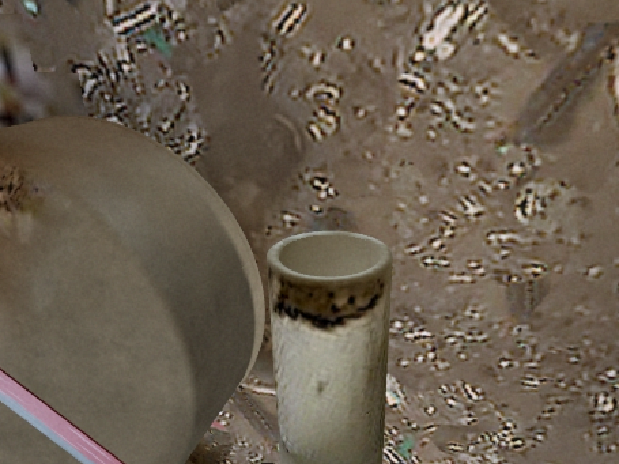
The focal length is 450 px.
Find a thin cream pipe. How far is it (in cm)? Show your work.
Pixel: (342, 463)
Edges: (276, 396), (386, 396)
Apparent size = 386 - 276 = 110 px
Physical size ≈ 2.5 cm
Depth = focal length · physical size / apparent size = 450 · 2.5 / 110 = 10.2 cm
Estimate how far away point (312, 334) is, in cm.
8.9
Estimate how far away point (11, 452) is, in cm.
21.6
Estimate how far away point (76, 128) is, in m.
0.202
